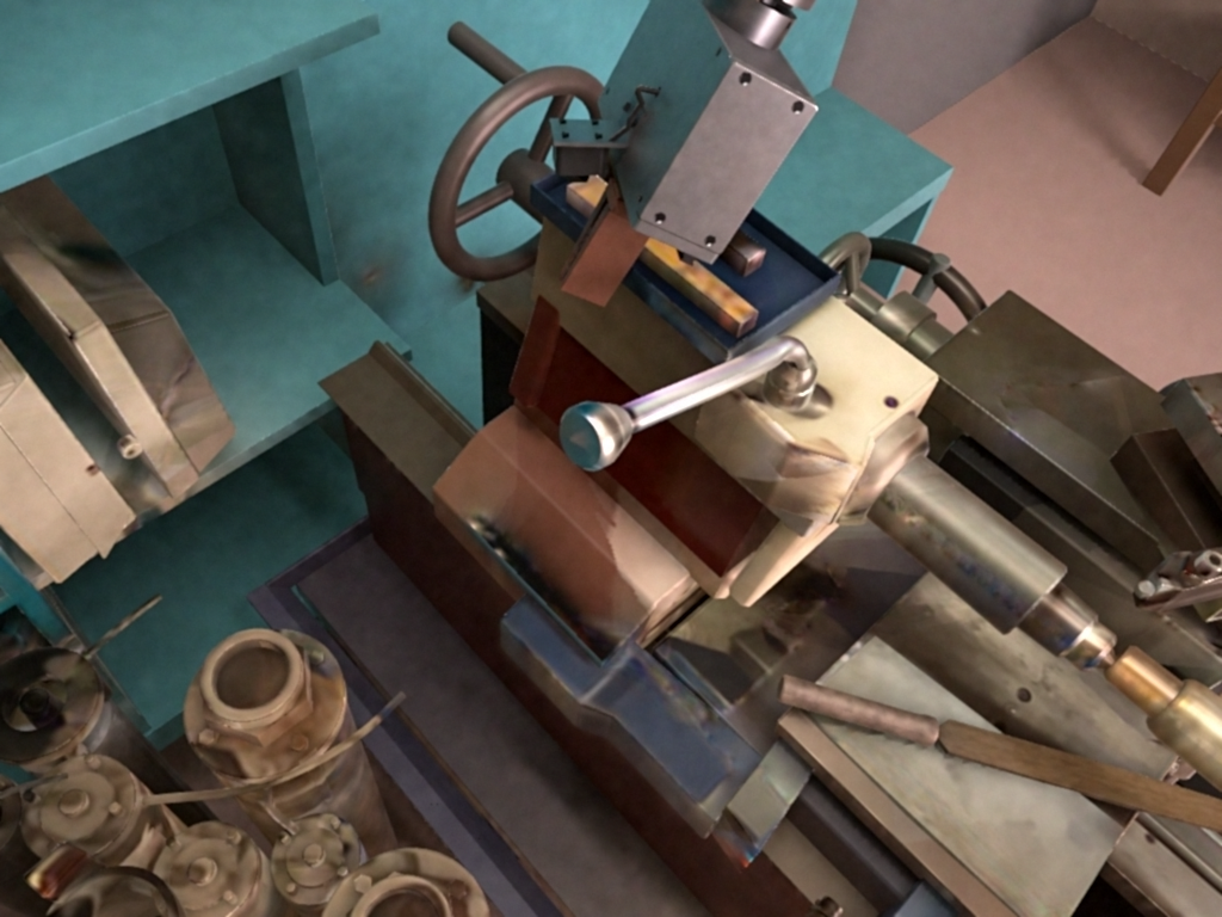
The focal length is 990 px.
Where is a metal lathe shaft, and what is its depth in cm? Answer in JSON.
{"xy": [1184, 730], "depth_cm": 50.6}
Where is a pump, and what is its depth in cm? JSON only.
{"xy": [297, 718], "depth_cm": 83.2}
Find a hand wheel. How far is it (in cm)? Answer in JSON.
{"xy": [971, 303], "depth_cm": 94.2}
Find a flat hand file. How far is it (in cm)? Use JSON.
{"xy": [920, 728], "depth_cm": 64.6}
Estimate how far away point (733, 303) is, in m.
0.57
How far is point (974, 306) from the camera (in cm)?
94.2
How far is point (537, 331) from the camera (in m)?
0.70
